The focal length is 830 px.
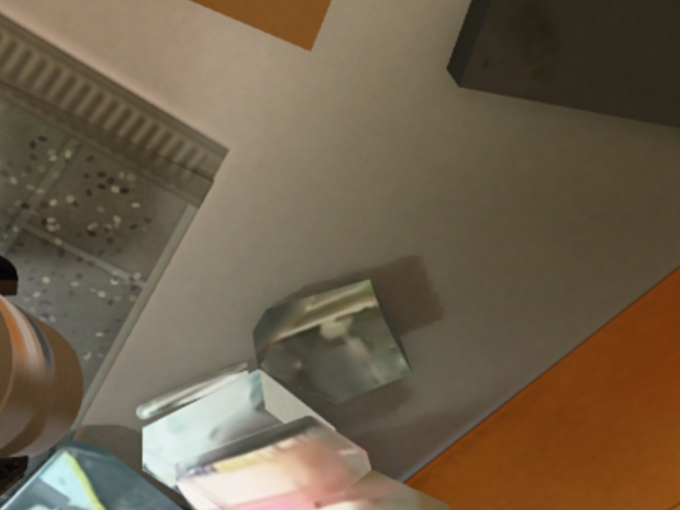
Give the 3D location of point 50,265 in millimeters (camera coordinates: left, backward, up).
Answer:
(129, -357, -5)

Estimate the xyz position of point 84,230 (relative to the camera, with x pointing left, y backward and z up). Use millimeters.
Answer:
(111, -349, 11)

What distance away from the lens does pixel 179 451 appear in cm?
40.6

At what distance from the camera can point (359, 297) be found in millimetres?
389

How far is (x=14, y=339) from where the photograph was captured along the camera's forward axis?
0.225 metres

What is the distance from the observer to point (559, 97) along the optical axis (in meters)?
0.337

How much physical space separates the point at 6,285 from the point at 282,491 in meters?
0.203

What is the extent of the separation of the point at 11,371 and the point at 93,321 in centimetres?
15.9

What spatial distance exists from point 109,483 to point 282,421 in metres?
0.100

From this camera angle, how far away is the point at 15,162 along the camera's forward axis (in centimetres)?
32.4

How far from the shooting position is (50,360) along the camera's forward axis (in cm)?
26.9

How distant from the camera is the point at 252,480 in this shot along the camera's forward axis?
0.412m

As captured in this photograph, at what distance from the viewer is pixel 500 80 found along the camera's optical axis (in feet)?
1.077

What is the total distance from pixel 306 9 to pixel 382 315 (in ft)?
0.456
